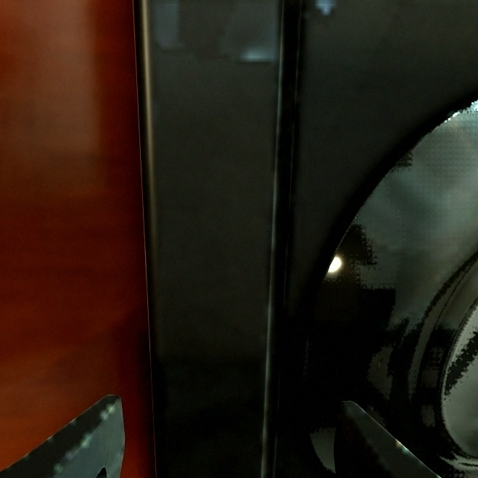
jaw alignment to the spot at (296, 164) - Right 16 millimeters / up 45 millimeters.
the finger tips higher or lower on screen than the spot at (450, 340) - Lower.
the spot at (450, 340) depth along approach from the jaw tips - 34 millimeters.
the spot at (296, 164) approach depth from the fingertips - 42 millimeters.
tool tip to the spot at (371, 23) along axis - 53 millimeters.
